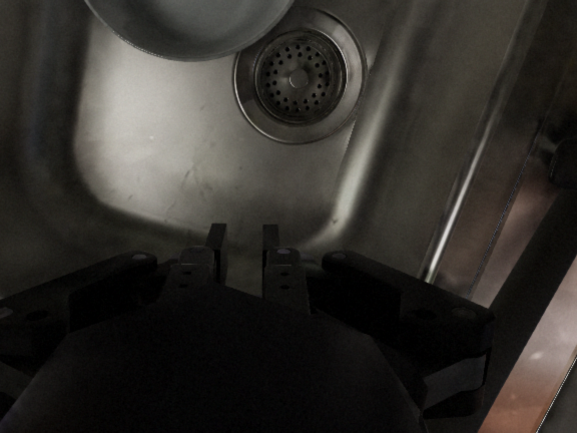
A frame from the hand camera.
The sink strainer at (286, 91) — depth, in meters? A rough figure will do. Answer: 0.44
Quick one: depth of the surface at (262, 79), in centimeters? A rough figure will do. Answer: 43
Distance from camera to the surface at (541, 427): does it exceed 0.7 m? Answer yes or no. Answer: no
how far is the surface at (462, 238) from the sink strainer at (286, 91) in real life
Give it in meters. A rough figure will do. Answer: 0.23
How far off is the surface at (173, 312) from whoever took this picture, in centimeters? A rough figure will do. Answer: 6
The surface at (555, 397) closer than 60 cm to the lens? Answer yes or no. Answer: yes
